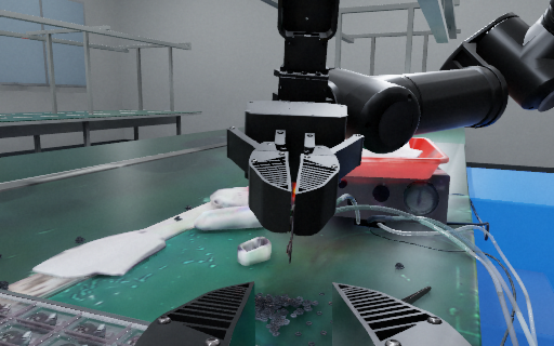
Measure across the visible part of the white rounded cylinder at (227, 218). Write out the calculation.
Physical size ≈ 2.9 cm
Edge pixels: (227, 207), (228, 229)
Size in pixels = √((228 − 227)² + (229 − 207)²) = 22 px
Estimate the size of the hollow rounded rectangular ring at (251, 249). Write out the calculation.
Physical size ≈ 4.0 cm
Edge pixels: (237, 255), (271, 246)
Size in pixels = √((271 − 237)² + (255 − 246)²) = 35 px
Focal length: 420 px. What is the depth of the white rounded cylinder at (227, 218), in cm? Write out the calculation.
Depth = focal length × physical size ÷ size in pixels = 420 × 2.9 ÷ 22 = 55.4 cm
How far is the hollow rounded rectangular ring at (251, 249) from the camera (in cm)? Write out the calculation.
Depth = focal length × physical size ÷ size in pixels = 420 × 4.0 ÷ 35 = 48.0 cm
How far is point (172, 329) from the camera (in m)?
0.109
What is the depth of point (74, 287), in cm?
40.5
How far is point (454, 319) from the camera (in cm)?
35.2
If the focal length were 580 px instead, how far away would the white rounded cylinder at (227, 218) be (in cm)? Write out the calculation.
Depth = focal length × physical size ÷ size in pixels = 580 × 2.9 ÷ 22 = 76.5 cm
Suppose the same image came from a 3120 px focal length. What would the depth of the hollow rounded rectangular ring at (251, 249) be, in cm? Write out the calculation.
Depth = focal length × physical size ÷ size in pixels = 3120 × 4.0 ÷ 35 = 356.6 cm
